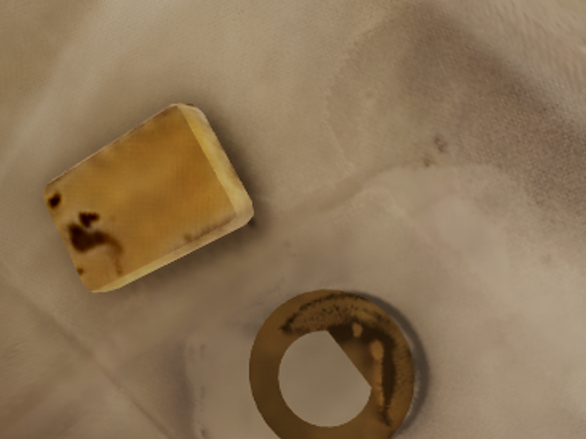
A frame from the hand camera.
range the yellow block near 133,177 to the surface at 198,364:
0.090 metres
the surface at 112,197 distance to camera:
0.363 metres
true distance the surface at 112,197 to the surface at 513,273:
0.166 metres
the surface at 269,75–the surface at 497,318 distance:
0.139 metres
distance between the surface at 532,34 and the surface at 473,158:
0.059 metres
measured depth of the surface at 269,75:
0.372 metres
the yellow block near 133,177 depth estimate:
0.360 metres
